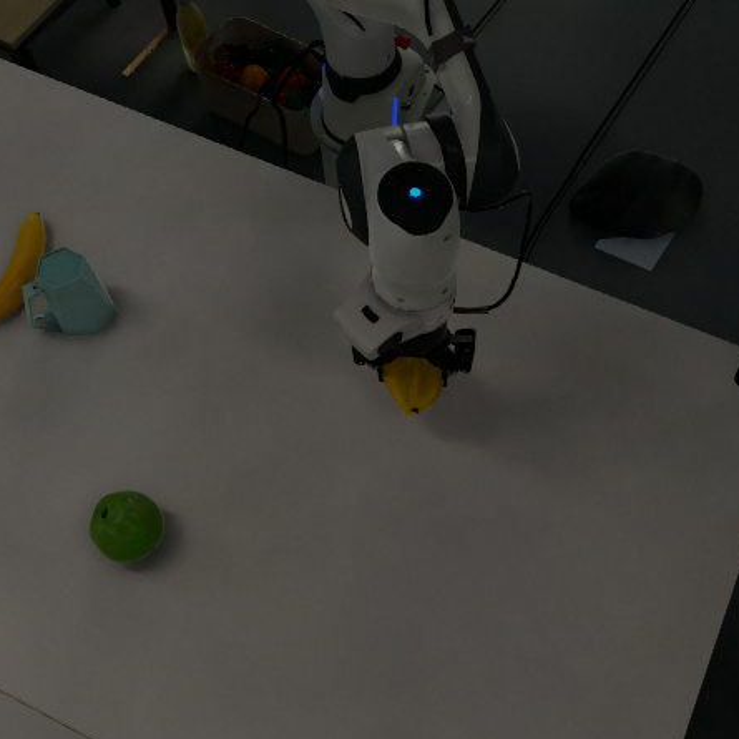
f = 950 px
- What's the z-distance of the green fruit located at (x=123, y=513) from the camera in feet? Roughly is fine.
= 4
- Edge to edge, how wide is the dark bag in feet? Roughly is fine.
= 1
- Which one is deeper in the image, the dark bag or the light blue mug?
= dark bag
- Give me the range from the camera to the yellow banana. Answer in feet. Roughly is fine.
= 4
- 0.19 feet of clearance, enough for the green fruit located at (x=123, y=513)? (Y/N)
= N
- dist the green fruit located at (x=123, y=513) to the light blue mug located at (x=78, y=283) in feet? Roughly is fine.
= 1
